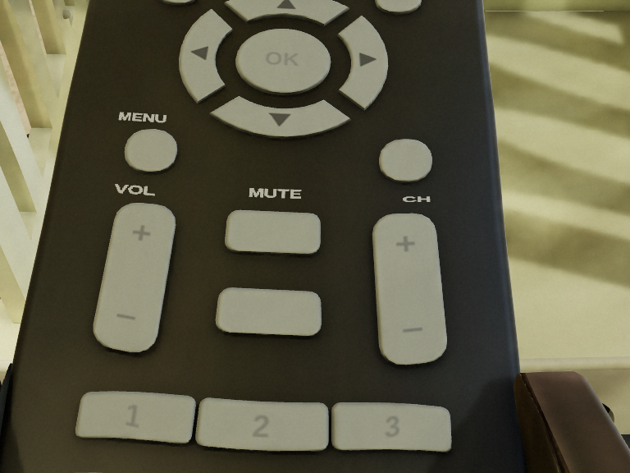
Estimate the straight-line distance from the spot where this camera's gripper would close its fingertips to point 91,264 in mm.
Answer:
27

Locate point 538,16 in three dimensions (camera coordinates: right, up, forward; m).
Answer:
(0.146, 0.144, 0.636)

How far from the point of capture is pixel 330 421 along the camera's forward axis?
9.4 cm

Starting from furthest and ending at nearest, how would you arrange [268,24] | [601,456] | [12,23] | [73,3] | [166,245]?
[73,3] > [12,23] > [268,24] > [166,245] > [601,456]

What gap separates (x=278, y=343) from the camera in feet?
0.326

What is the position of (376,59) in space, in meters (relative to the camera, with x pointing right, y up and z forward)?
(0.008, 0.023, 0.126)

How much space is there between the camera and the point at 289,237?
0.107 m

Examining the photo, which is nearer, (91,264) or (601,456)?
(601,456)

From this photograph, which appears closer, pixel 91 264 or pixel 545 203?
pixel 91 264

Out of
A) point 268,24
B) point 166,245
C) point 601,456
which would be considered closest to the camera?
point 601,456

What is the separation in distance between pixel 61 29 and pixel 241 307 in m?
0.496

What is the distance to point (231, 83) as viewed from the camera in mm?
123

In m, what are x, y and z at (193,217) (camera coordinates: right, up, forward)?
(-0.014, 0.002, 0.110)

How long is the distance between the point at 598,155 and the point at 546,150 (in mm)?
30

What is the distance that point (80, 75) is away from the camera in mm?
125

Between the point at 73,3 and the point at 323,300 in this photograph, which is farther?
the point at 73,3

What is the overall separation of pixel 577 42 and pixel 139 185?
0.556 meters

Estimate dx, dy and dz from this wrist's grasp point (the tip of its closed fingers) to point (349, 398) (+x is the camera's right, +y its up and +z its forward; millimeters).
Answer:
(9, 5, -10)

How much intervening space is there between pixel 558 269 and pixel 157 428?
457 mm

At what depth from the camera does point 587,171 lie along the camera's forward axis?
22.16 inches

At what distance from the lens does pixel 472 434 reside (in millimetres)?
96

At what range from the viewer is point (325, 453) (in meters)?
0.092

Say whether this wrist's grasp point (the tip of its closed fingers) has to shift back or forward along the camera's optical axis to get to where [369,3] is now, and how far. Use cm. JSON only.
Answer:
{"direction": "forward", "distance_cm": 2.8}

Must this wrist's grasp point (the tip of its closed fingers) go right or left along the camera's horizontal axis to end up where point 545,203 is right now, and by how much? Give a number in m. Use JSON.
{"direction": "right", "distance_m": 0.136}

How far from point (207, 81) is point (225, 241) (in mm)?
26

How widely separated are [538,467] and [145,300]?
4.3 centimetres

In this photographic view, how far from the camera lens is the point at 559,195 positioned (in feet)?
1.815
